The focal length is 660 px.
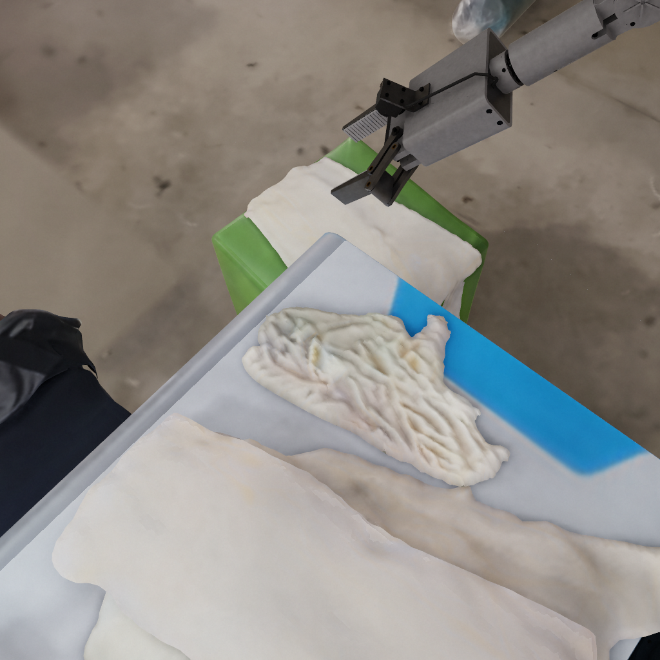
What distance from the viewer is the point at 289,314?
2.518ft

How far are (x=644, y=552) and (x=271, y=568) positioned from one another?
14.07 inches

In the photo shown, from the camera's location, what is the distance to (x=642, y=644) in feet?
3.540

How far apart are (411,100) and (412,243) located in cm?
61.6

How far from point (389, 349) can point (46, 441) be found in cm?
60.1

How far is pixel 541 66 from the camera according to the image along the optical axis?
0.561 meters

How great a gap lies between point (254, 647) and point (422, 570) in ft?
0.510

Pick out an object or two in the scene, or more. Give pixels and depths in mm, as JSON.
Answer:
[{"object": "dark grey cloth", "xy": [44, 330], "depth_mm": 1111}, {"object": "cream shirt", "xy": [350, 369], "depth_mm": 729}]

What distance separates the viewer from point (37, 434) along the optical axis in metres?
1.028

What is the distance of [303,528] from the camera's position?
59.2 centimetres

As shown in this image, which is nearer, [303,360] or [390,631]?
[390,631]

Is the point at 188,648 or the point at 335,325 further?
the point at 335,325

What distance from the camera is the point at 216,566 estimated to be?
1.907 ft

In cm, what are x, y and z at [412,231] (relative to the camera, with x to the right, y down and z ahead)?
(15.7, -18.9, 126.3)

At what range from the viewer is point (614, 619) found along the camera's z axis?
608 millimetres

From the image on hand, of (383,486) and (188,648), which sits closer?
(188,648)

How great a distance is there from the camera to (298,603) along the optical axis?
0.564 meters

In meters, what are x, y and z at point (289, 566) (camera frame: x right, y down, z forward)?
(-0.035, 0.207, 0.578)
